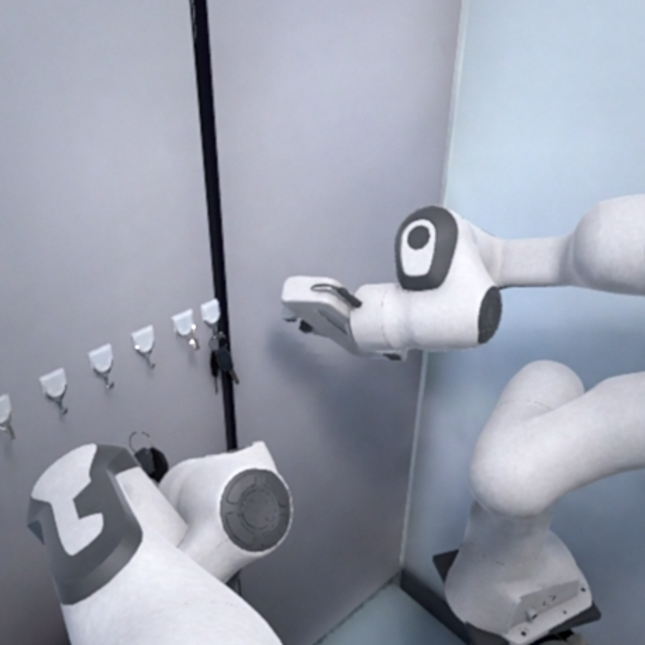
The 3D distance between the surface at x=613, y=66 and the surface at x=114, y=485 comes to 813mm.
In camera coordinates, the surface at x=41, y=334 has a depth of 820mm.
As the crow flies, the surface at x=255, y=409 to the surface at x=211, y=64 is 528mm.
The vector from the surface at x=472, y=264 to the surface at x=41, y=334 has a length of 500mm.
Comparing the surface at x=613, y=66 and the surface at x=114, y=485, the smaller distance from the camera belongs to the surface at x=114, y=485.
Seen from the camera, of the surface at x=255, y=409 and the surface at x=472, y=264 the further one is the surface at x=255, y=409.
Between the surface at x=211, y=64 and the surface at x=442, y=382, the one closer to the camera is the surface at x=211, y=64.
